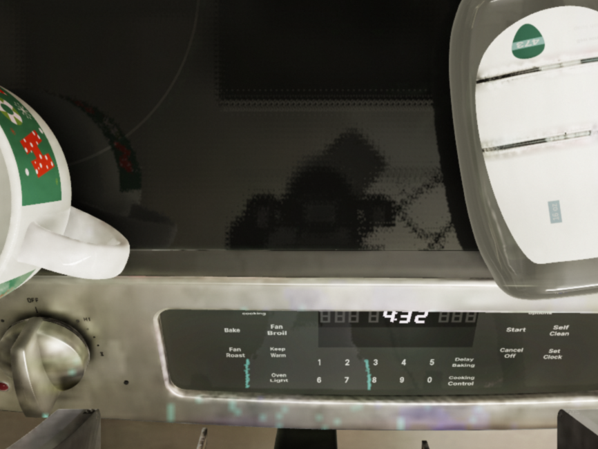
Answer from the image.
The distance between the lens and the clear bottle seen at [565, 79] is 0.283 m.
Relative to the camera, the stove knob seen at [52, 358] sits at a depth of 0.357 m.
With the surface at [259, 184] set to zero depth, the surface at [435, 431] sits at 0.965 m.
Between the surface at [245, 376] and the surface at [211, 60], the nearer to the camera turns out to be the surface at [211, 60].
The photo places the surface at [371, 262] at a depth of 0.348 m.
